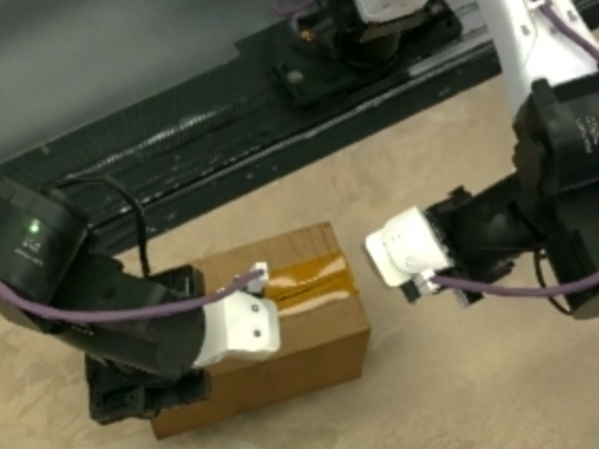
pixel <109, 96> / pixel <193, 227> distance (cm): 17.9
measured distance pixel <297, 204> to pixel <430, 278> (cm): 45.4
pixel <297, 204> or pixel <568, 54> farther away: pixel <297, 204>
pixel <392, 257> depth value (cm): 94.6
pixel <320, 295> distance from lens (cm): 116.6
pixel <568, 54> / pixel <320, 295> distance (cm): 34.9
